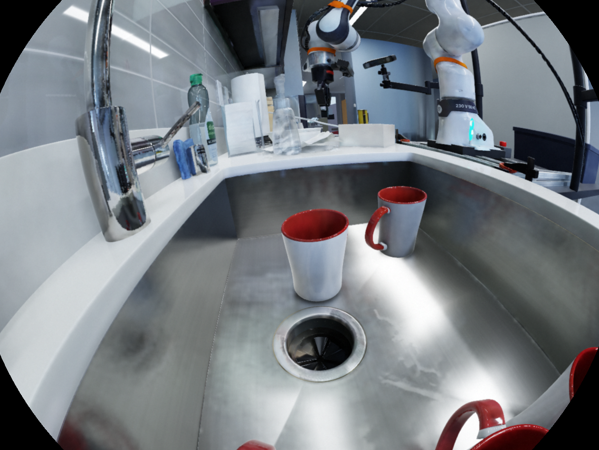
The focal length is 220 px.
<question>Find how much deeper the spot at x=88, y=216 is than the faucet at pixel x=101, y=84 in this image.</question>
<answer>About 4.6 centimeters.</answer>
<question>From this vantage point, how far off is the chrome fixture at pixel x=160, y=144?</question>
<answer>About 21.0 centimeters.</answer>
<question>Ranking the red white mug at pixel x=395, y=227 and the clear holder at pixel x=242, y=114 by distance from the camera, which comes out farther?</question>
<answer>The clear holder.</answer>
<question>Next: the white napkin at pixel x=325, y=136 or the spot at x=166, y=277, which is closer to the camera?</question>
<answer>The spot at x=166, y=277.</answer>
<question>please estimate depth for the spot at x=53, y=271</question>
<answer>About 10.1 centimeters.</answer>
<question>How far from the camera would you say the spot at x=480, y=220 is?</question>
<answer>About 27.4 centimeters.</answer>
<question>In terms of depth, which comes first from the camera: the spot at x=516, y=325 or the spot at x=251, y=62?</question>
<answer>The spot at x=516, y=325.</answer>
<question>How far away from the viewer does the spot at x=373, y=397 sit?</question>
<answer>About 17.3 centimeters.</answer>
